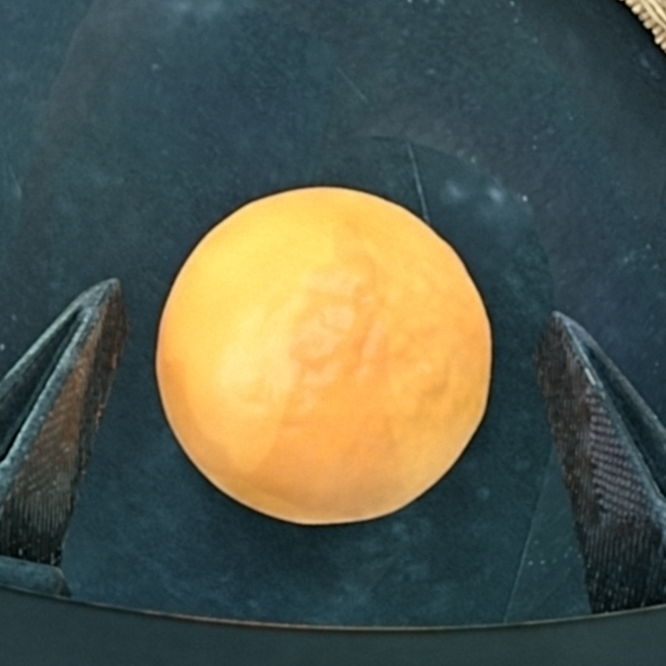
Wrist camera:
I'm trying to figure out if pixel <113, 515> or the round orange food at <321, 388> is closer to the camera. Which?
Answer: The round orange food at <321, 388>.
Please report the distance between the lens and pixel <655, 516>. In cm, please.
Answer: 7.7 centimetres.
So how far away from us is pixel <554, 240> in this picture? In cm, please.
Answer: 16.4 centimetres.
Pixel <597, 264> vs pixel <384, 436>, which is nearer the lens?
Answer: Pixel <384, 436>.
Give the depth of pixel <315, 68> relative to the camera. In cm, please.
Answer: 15.2 centimetres.
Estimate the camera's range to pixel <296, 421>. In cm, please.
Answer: 9.3 centimetres.
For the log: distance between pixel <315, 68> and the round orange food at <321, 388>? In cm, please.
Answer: 10.1 centimetres.
